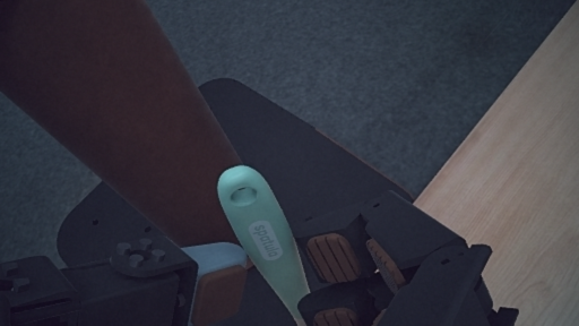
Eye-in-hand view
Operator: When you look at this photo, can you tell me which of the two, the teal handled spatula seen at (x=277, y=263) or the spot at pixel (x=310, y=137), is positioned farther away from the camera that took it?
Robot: The spot at pixel (x=310, y=137) is more distant.
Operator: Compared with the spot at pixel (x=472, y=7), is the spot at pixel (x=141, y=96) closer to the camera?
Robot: Yes
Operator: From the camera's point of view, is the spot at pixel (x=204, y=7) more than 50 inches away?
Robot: Yes
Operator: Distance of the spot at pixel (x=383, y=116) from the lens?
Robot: The camera is 49.7 inches from the spot at pixel (x=383, y=116).
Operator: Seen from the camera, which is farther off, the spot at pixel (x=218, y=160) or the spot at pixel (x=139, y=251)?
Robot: That's the spot at pixel (x=218, y=160).
